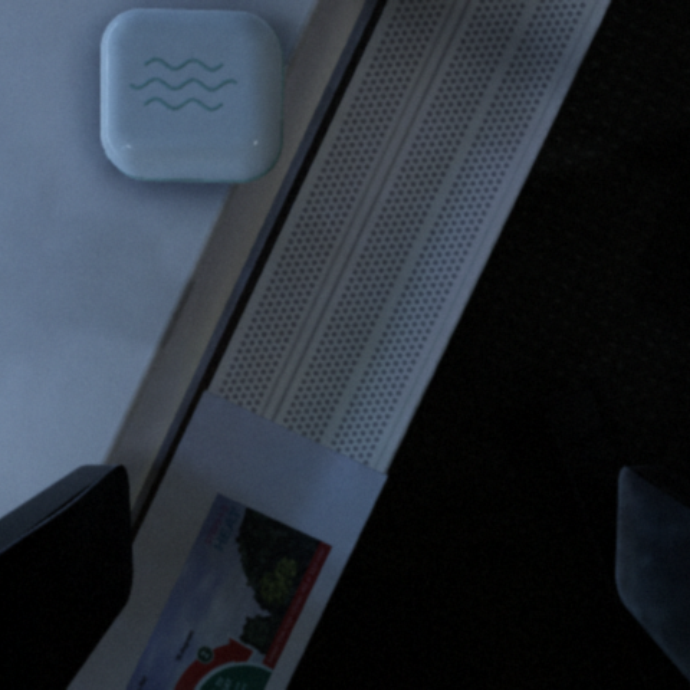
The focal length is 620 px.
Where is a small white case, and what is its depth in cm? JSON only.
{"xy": [219, 62], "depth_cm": 17.5}
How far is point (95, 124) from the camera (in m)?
0.20
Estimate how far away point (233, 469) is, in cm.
36.9
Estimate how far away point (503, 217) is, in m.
0.36
